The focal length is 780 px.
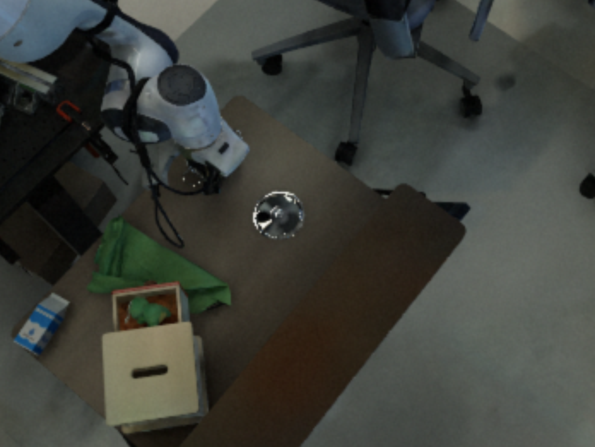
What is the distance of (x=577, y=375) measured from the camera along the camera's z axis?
2.037 m

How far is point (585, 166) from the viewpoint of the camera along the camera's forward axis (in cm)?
225.5

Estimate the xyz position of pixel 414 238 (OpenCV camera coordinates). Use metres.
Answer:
(0.201, 0.026, 1.325)

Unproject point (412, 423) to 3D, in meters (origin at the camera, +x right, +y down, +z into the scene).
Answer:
(0.302, 0.523, 2.019)

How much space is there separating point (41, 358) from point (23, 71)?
538mm

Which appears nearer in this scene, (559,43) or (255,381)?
(255,381)

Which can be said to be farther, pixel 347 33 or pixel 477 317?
pixel 347 33

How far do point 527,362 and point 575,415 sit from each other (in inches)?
7.12

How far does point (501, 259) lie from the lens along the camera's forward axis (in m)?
2.167

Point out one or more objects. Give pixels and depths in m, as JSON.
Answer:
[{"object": "silver pot lid", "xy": [276, 216], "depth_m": 1.474}, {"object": "green plush toy", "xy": [158, 315], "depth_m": 1.322}, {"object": "wooden box", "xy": [175, 348], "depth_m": 1.294}, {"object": "green cloth", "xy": [129, 257], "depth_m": 1.450}]

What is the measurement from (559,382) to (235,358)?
1.047 meters

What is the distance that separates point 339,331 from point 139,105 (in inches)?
18.68

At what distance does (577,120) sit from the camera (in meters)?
2.311

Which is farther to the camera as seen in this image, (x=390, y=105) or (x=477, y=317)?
(x=390, y=105)

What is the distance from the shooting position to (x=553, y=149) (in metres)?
2.281

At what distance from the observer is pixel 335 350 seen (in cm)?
126.4

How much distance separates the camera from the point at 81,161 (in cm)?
235.3

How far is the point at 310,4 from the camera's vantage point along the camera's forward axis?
98.99 inches
